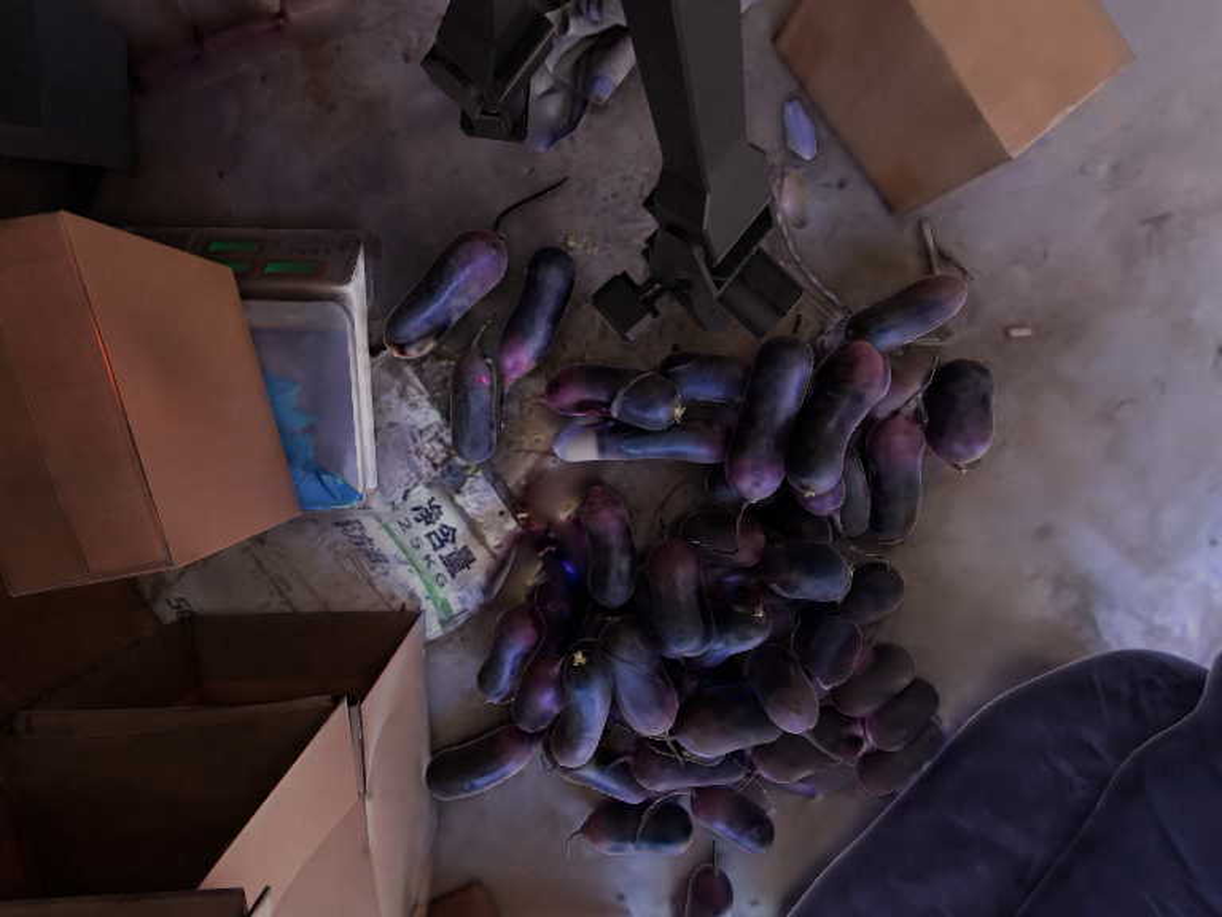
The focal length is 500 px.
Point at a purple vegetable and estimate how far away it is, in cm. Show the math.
Location: (756, 456)
Edge pixels: (732, 435), (784, 453)
Size in the image = sqrt((784 - 732)**2 + (453 - 435)**2) = 55 px
True size ~ 6.2 cm
Distance = focal length * true size / size in the image = 500 * 6.2 / 55 = 56.4 cm
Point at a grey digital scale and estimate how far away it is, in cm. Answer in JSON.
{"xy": [325, 368], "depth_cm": 52.9}
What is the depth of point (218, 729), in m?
0.461
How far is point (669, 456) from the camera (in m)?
0.613
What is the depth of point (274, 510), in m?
0.507
